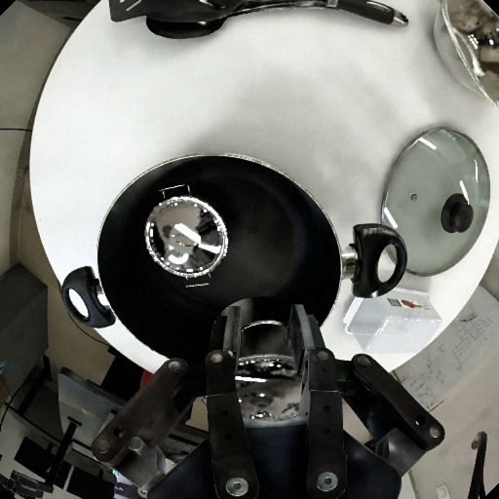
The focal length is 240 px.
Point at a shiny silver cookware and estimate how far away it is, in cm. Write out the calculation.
Position in the image: (195, 242)
Edge pixels: (156, 206), (216, 267)
Span in pixels = √((216 − 156)² + (267 − 206)²) = 86 px
Physical span ≈ 9.9 cm
Depth = focal length × physical span ÷ span in pixels = 240 × 9.9 ÷ 86 = 27.6 cm
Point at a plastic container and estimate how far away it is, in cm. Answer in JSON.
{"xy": [378, 334], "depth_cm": 27.7}
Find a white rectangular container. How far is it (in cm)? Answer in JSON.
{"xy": [357, 301], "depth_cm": 32.4}
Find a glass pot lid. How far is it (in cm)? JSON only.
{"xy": [440, 160], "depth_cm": 22.7}
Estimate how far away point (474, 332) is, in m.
0.94
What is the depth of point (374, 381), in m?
0.08
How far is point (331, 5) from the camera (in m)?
0.15
